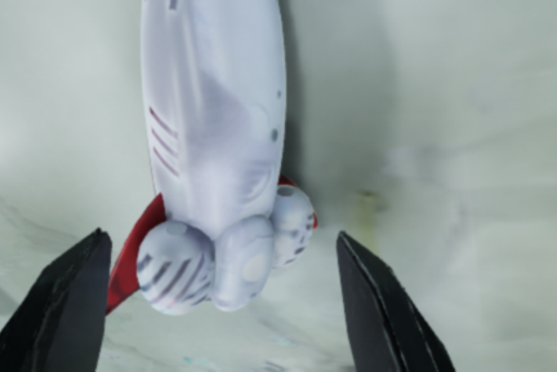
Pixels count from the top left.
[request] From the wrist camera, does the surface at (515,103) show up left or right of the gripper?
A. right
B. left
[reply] A. right
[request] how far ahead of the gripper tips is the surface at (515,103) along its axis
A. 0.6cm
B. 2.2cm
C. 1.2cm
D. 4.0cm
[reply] D. 4.0cm
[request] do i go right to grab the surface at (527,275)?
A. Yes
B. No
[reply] A. Yes
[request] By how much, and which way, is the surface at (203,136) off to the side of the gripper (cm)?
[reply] left 0.6cm
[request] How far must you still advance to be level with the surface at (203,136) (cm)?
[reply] 1.9cm
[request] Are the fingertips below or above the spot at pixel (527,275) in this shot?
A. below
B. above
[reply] B. above
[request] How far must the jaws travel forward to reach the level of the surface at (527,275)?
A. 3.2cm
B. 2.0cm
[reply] B. 2.0cm
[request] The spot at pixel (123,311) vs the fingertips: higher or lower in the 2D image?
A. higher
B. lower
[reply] B. lower
